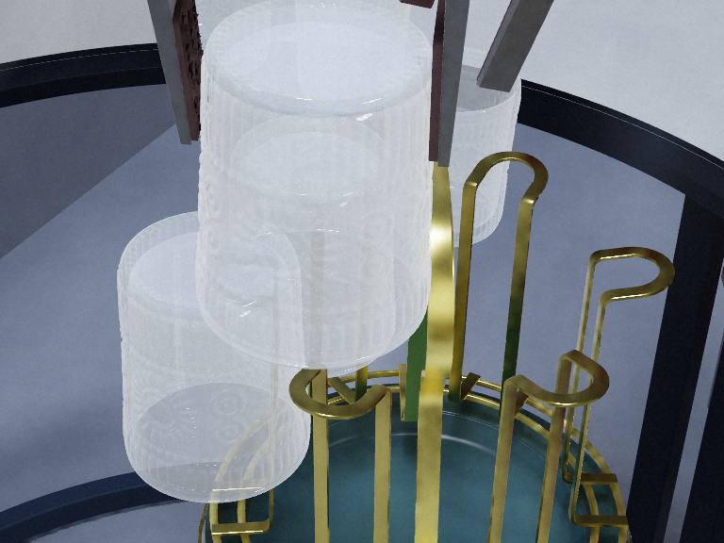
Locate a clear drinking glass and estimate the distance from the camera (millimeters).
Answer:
[305, 88], 447 millimeters

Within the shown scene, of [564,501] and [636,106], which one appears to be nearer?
[564,501]

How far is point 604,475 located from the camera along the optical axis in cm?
70.9

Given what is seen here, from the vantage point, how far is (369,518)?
28.21 inches

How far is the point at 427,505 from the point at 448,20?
263 millimetres

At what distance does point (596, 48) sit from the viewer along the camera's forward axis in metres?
2.019

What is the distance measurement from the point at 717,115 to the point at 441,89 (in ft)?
4.952

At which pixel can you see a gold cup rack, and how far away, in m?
(377, 436), 0.578 m

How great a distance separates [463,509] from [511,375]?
67 millimetres

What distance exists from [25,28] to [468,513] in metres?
0.960

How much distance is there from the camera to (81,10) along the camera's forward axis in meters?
1.599

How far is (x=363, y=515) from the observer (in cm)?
71.8

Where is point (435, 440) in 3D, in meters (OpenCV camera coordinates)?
(0.029, 0.067, 0.613)

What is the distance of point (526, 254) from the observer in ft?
2.209

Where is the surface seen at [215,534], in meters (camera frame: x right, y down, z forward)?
(-0.064, 0.115, 0.674)

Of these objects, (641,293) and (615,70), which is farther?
(615,70)

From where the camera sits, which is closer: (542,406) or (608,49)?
(542,406)

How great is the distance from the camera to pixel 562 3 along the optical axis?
6.955 feet

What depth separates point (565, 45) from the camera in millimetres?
2023
